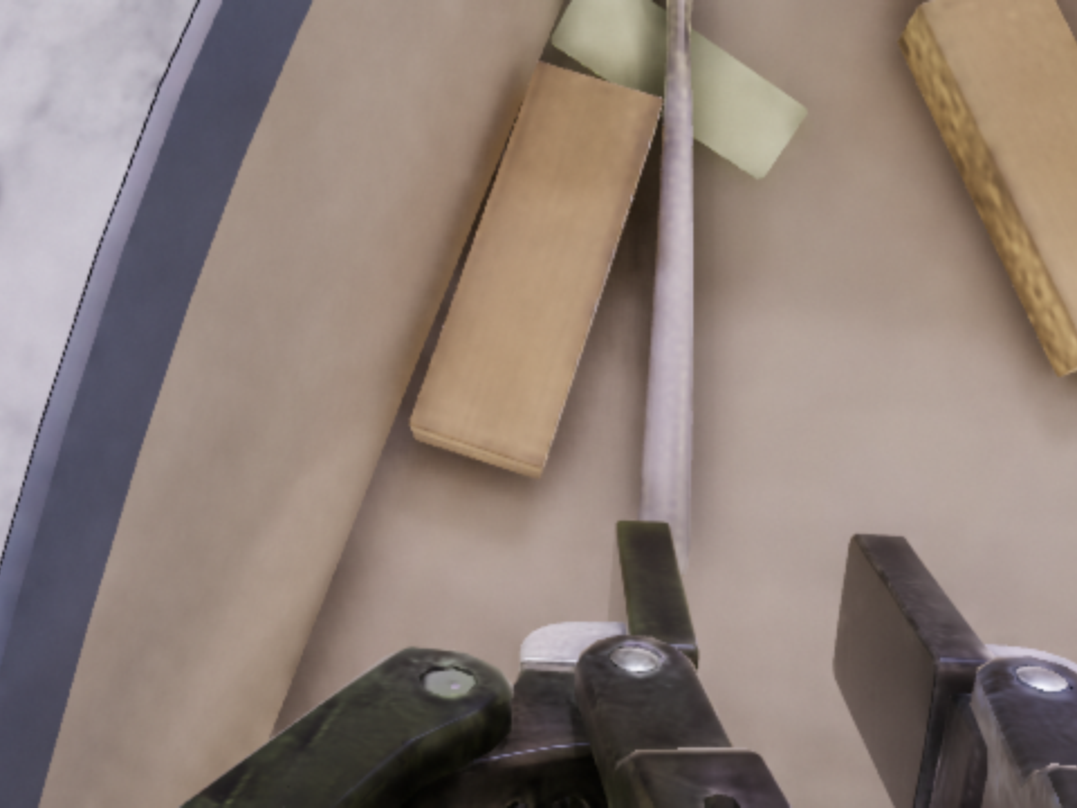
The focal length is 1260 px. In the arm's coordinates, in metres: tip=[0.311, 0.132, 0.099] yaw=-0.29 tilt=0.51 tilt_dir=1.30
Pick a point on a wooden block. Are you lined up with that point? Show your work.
Wooden block: pixel (494, 313)
Where the gripper would land: (683, 617)
Error right in the picture ≈ -0.038 m
Error up in the picture ≈ 0.052 m
Picture right, in the arm's axes = (cos(yaw), sin(yaw)) = (cos(-0.29), sin(-0.29)) = (0.958, -0.286)
Picture up, in the arm's axes = (-sin(yaw), cos(yaw)) = (0.286, 0.958)
Move = error right × picture right + error up × picture up = -0.038 × (0.958, -0.286) + 0.052 × (0.286, 0.958) = (-0.022, 0.061) m
Goal = tip + move = (0.311, 0.132) + (-0.022, 0.061) = (0.289, 0.193) m
Distance to move = √((-0.022)² + 0.061²) = 0.065 m
Lined up (within 0.02 m)? 0.065 ≥ 0.02, so no
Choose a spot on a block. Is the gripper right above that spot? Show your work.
Block: pixel (999, 63)
Where the gripper would land: (683, 617)
Error right in the picture ≈ 0.057 m
Error up in the picture ≈ 0.107 m
Picture right, in the arm's axes = (cos(yaw), sin(yaw)) = (cos(-0.29), sin(-0.29)) = (0.958, -0.286)
Picture up, in the arm's axes = (-sin(yaw), cos(yaw)) = (0.286, 0.958)
Move = error right × picture right + error up × picture up = 0.057 × (0.958, -0.286) + 0.107 × (0.286, 0.958) = (0.085, 0.086) m
Goal = tip + move = (0.311, 0.132) + (0.085, 0.086) = (0.396, 0.218) m
Distance to move = √(0.085² + 0.086²) = 0.121 m
Lined up (within 0.02 m)? 0.121 ≥ 0.02, so no
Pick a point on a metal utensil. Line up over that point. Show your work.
Metal utensil: pixel (672, 346)
Where the gripper would land: (683, 617)
Error right in the picture ≈ -0.003 m
Error up in the picture ≈ 0.050 m
Picture right, in the arm's axes = (cos(yaw), sin(yaw)) = (cos(-0.29), sin(-0.29)) = (0.958, -0.286)
Picture up, in the arm's axes = (-sin(yaw), cos(yaw)) = (0.286, 0.958)
Move = error right × picture right + error up × picture up = -0.003 × (0.958, -0.286) + 0.050 × (0.286, 0.958) = (0.011, 0.049) m
Goal = tip + move = (0.311, 0.132) + (0.011, 0.049) = (0.322, 0.181) m
Distance to move = √(0.011² + 0.049²) = 0.050 m
Lined up already (within 0.02 m)? 0.050 ≥ 0.02, so no
